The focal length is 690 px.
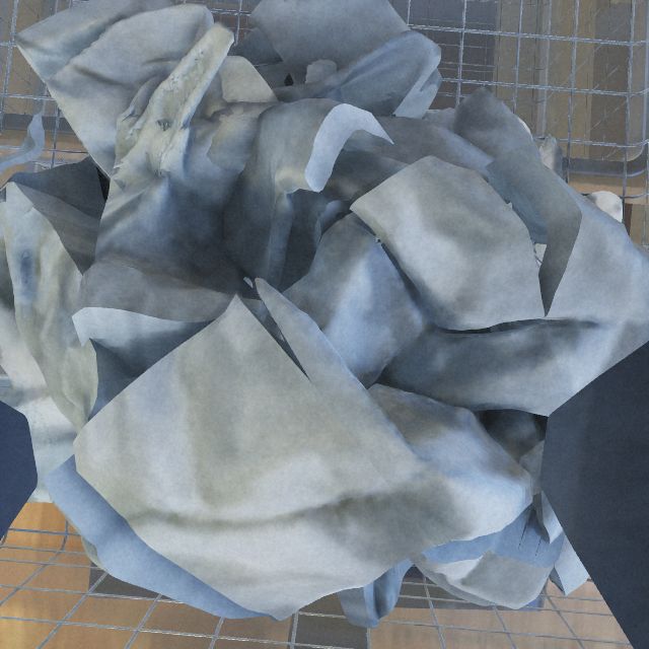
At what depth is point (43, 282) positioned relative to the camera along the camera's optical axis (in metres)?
0.287

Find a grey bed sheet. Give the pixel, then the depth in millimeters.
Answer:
(243, 454), 207 millimeters

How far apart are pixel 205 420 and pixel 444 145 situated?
0.159 metres

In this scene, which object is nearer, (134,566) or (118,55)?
(134,566)

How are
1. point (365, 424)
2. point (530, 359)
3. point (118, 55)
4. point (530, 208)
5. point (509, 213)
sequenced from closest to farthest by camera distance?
point (365, 424)
point (509, 213)
point (530, 359)
point (530, 208)
point (118, 55)

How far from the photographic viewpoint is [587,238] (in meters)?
0.218

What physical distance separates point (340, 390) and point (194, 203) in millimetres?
135

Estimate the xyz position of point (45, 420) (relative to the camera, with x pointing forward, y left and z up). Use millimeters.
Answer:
(368, 150, -51)

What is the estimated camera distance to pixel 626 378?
7.4 cm

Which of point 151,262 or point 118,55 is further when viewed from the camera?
point 118,55

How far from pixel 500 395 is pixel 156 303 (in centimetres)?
12.2

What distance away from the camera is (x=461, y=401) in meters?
0.242

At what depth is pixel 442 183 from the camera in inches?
8.37

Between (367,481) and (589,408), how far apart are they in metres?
0.116

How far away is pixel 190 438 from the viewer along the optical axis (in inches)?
8.65

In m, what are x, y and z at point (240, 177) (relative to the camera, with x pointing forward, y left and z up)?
(0.292, 0.036, 0.062)

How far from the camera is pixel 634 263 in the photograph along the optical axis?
226 mm

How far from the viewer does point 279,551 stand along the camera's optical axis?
212mm
